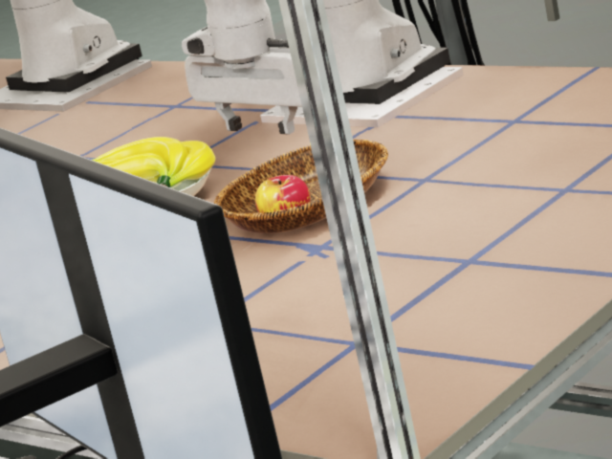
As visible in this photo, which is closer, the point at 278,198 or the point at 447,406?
the point at 447,406

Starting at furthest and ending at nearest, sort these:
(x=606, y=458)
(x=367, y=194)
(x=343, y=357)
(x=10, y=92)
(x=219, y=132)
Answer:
(x=10, y=92) → (x=606, y=458) → (x=219, y=132) → (x=367, y=194) → (x=343, y=357)

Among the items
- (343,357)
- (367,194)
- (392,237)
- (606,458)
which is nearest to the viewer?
(343,357)

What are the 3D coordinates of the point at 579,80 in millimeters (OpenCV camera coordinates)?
(434, -237, 3025)

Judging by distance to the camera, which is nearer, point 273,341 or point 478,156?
point 273,341

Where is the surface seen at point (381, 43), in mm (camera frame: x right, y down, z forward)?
(122, -302, 3088)

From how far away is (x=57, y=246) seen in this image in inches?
71.66

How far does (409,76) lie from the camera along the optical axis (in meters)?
3.13

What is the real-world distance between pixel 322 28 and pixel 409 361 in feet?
1.74

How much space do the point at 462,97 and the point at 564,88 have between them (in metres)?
0.17

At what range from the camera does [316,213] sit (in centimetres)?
263.9

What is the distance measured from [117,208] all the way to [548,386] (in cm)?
68.8

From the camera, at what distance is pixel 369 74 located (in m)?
3.10

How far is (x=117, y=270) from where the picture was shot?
5.628ft

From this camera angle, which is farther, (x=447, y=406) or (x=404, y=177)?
(x=404, y=177)

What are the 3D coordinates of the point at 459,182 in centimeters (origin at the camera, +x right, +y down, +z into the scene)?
(21.8, -6.7, 270.3)

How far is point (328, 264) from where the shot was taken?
2.52 meters

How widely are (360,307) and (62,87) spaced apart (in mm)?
1790

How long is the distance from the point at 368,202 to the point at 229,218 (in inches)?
8.00

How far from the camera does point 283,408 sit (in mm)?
2134

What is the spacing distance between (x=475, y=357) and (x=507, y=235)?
35.5 cm

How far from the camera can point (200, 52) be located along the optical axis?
2629 millimetres

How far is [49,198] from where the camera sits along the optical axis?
179.5 cm
